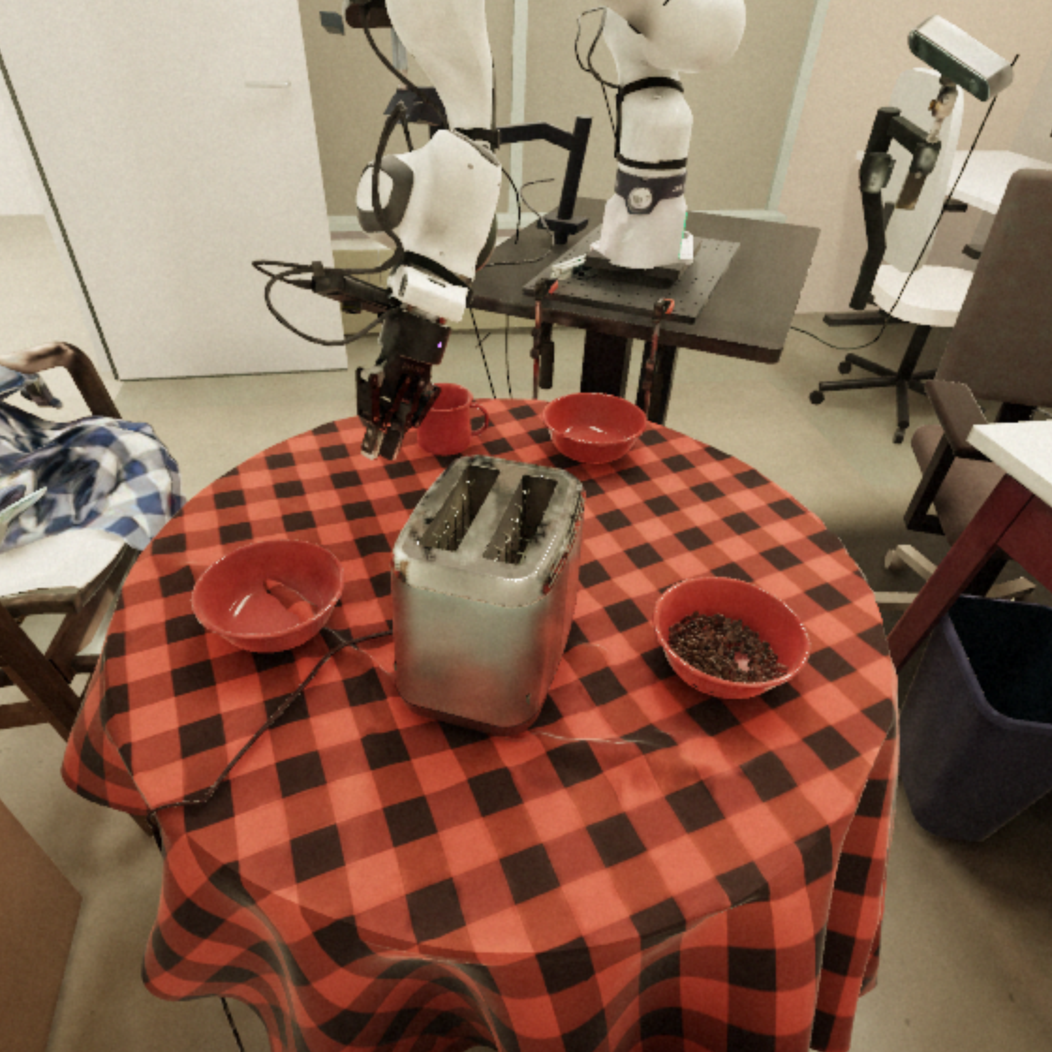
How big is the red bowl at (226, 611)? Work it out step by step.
Actual size ≈ 15.7 cm
Edge pixels: (191, 595), (340, 595)
Apparent size = 340 − 191 = 149 px
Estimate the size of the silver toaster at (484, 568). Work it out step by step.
Actual size ≈ 26.8 cm
Edge pixels: (457, 724), (504, 458)
Apparent size = √((504 − 457)² + (724 − 458)²) = 270 px
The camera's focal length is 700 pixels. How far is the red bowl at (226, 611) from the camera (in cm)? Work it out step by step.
Distance from the camera = focal length × actual size / apparent size = 700 × 15.7 / 149 = 73.8 cm
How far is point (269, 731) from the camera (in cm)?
68.8
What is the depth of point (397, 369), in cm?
79.0
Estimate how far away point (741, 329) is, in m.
1.14
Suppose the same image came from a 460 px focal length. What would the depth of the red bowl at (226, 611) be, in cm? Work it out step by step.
Distance from the camera = focal length × actual size / apparent size = 460 × 15.7 / 149 = 48.5 cm
